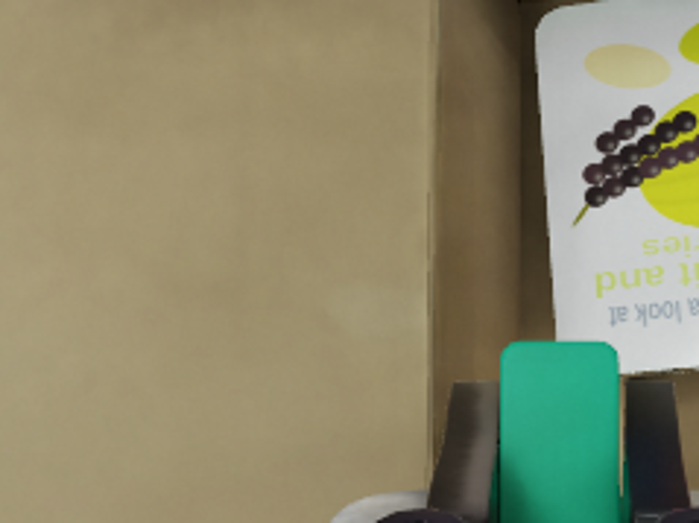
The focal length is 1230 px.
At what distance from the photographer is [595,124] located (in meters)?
0.33

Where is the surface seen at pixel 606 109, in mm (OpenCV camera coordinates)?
(68, -41, 325)

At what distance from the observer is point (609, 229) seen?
1.047ft

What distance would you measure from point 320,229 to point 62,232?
0.06 metres

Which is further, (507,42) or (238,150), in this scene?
(507,42)

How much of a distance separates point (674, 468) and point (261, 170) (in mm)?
163

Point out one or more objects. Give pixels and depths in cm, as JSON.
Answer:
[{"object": "green block", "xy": [580, 489], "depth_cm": 15.0}]

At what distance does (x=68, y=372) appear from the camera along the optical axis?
0.28 meters

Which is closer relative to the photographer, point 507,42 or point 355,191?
point 355,191

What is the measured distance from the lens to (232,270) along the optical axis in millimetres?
284

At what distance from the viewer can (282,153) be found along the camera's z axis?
28.8 cm

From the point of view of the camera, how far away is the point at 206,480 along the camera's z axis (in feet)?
0.90

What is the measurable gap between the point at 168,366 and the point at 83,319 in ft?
0.07

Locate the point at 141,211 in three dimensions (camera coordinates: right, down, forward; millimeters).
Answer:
(-45, -10, 285)

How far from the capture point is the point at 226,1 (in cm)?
29.2

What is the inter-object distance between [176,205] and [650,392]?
15.0 cm

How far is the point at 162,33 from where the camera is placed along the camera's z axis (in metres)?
0.29
